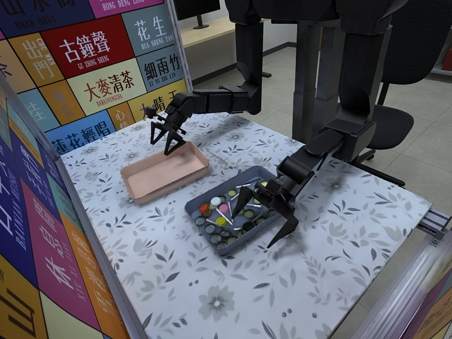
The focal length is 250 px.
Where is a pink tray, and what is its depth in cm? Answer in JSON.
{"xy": [141, 185], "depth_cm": 82.1}
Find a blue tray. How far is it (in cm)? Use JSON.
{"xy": [254, 171], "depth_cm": 76.7}
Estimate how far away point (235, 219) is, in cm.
65.9
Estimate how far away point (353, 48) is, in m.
0.581
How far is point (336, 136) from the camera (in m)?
0.648
